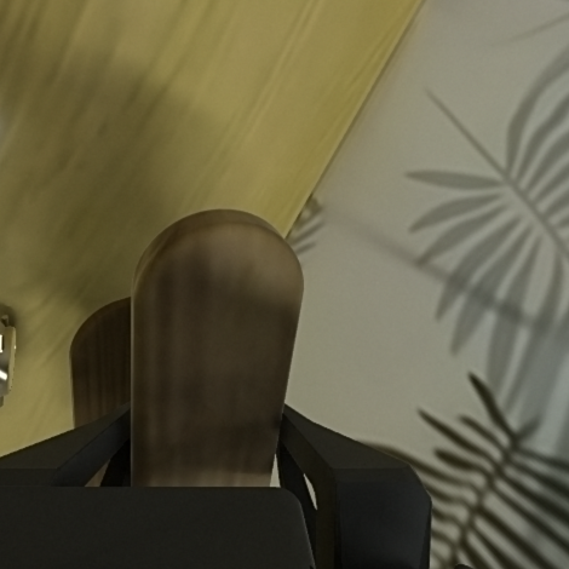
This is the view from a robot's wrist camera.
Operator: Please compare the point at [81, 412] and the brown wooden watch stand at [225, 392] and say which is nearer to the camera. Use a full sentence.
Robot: Of the point at [81, 412] and the brown wooden watch stand at [225, 392], the camera is closer to the brown wooden watch stand at [225, 392].
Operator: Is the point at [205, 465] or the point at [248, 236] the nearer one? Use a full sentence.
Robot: Between the point at [205, 465] and the point at [248, 236], the lens is nearest to the point at [248, 236].
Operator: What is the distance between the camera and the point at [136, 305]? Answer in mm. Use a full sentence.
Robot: The range from the camera to the point at [136, 305] is 109 mm.
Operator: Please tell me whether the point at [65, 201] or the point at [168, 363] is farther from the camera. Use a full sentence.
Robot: Between the point at [65, 201] and the point at [168, 363], the object deeper in the scene is the point at [65, 201].
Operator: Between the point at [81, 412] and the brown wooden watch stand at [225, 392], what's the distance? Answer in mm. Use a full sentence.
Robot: The estimated distance from the brown wooden watch stand at [225, 392] to the point at [81, 412] is 89 mm.
